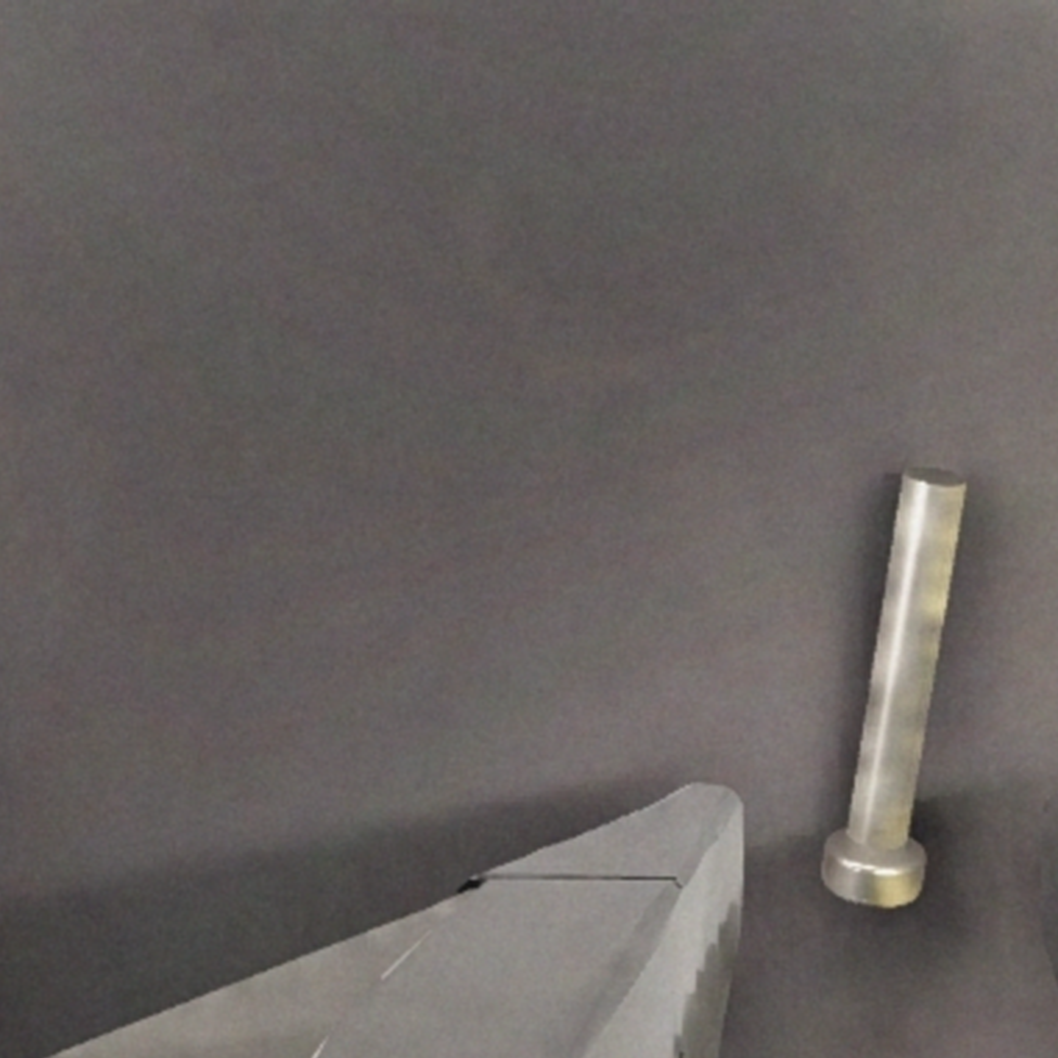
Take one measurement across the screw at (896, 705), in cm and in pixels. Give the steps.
Physical size ≈ 2.9 cm
Opposite edges: (868, 904), (930, 468)
Size in the image = sqrt((930 - 868)^2 + (904 - 468)^2) = 440 px
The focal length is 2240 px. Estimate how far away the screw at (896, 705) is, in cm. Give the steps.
Depth = focal length * physical size / size in the image = 2240 * 2.9 / 440 = 14.8 cm
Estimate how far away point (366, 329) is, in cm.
14.1
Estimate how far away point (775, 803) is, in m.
0.15
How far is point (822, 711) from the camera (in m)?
0.15
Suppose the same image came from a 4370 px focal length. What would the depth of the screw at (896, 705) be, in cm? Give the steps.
Depth = focal length * physical size / size in the image = 4370 * 2.9 / 440 = 28.8 cm
